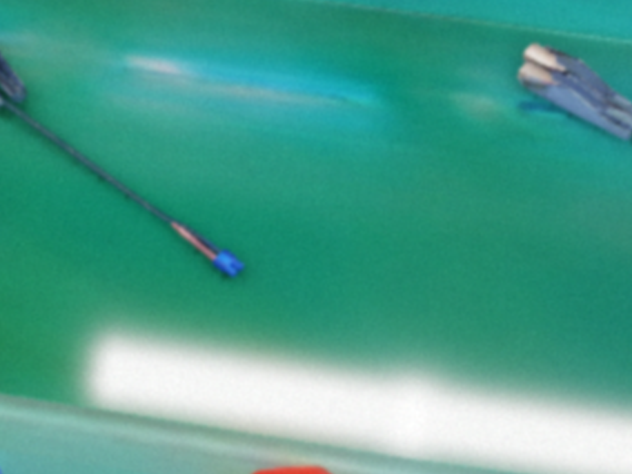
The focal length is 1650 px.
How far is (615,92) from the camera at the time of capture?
1.666 m

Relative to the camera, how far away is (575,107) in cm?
166.0

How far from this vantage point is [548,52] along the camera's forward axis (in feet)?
5.528

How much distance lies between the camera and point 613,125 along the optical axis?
5.414ft

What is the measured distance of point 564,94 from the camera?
165.5 cm

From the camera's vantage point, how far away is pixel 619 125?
1.663 meters
